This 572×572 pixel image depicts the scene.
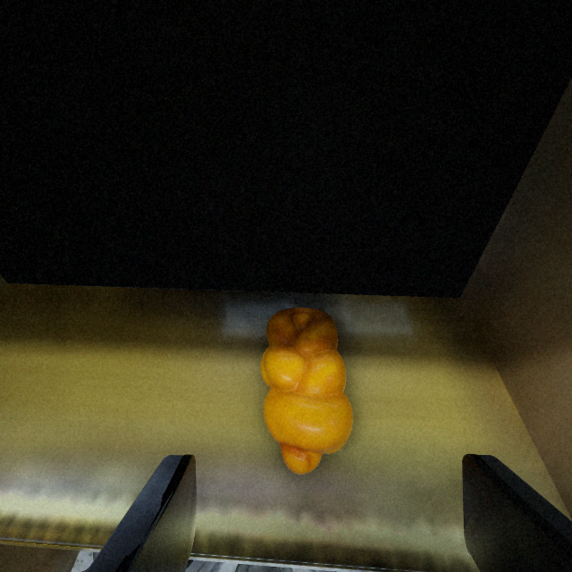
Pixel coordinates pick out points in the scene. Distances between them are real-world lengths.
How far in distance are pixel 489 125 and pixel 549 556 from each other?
0.145 m

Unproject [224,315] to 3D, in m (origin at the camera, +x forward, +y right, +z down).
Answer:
(0.189, -0.037, 0.018)

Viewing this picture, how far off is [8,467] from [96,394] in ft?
0.127

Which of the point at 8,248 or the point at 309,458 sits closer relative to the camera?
the point at 309,458

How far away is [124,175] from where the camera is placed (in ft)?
0.512

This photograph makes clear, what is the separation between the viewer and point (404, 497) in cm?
11.7

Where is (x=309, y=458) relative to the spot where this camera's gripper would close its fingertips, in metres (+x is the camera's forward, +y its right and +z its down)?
(0.042, -0.001, 0.016)

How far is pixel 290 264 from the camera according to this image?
0.615 ft

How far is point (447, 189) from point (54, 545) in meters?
0.215

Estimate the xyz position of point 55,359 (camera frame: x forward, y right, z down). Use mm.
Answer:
(166, -123, 40)

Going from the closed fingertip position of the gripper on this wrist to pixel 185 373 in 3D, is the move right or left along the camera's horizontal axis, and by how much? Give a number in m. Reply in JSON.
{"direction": "left", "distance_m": 0.061}

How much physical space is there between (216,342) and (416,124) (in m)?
0.144

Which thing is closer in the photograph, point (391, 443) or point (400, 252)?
point (391, 443)

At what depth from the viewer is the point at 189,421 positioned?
14.0cm

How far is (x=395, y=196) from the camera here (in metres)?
0.154

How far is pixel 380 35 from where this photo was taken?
0.373ft

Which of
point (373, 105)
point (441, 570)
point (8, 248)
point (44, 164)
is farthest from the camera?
point (8, 248)

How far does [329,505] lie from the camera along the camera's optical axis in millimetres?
116

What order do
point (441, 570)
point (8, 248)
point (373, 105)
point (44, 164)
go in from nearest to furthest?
point (441, 570) < point (373, 105) < point (44, 164) < point (8, 248)

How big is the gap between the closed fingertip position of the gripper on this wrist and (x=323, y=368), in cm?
5.9

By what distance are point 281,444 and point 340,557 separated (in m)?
0.039

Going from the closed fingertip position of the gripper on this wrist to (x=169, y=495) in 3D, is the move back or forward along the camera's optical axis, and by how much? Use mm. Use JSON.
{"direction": "back", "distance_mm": 21}

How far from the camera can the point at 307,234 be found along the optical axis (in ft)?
0.566

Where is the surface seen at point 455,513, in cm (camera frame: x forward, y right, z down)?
(11.3, 6.2, 8.3)

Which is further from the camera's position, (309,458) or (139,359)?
(139,359)

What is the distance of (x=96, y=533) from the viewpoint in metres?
0.111

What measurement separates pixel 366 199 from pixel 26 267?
0.219 meters
